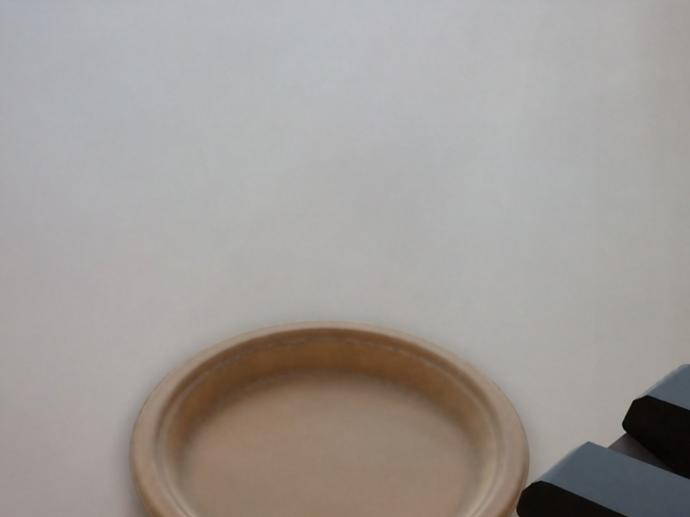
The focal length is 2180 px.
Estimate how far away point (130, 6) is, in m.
1.608
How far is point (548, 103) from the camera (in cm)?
155.8
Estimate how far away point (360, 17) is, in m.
1.620
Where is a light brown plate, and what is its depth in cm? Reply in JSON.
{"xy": [415, 434], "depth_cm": 128.6}
